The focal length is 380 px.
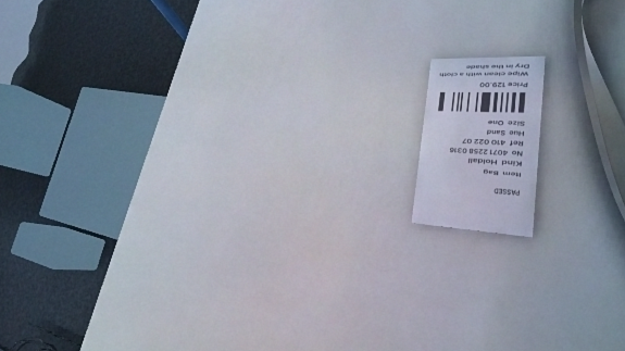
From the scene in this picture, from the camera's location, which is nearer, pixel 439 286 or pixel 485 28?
pixel 439 286

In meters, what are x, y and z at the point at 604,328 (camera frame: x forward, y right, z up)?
(0.157, 0.123, -0.065)

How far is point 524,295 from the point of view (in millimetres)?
169

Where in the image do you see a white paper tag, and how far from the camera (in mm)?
(455,174), 190 mm

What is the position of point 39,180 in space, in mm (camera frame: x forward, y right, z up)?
(1388, -992, -22)

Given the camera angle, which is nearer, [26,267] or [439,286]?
[439,286]

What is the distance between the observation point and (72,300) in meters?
1.21

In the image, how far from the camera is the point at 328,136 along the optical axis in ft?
0.72

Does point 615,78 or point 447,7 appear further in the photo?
point 447,7

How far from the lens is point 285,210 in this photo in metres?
0.22

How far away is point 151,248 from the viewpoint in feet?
0.80

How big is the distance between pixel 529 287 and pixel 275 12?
0.22 meters

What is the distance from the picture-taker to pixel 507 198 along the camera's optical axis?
0.18 metres

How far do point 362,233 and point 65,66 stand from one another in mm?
1677

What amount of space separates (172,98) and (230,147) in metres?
0.06

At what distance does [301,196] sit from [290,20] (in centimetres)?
11.6

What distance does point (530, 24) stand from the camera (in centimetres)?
19.9

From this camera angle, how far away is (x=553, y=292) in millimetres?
166
